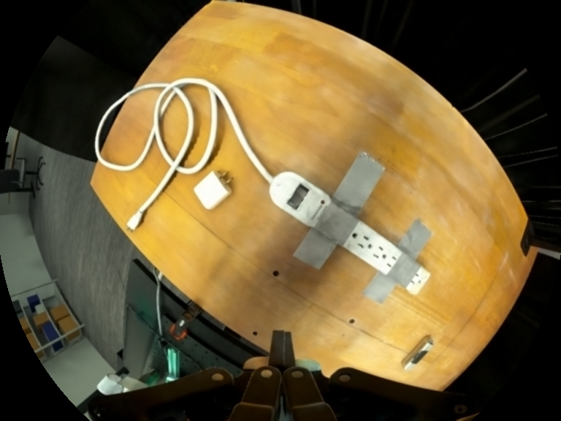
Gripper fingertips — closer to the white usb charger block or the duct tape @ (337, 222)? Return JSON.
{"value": "duct tape"}
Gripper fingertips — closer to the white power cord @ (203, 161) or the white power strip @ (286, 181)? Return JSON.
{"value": "white power strip"}
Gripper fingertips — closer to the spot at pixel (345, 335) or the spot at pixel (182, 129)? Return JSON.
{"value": "spot at pixel (345, 335)"}
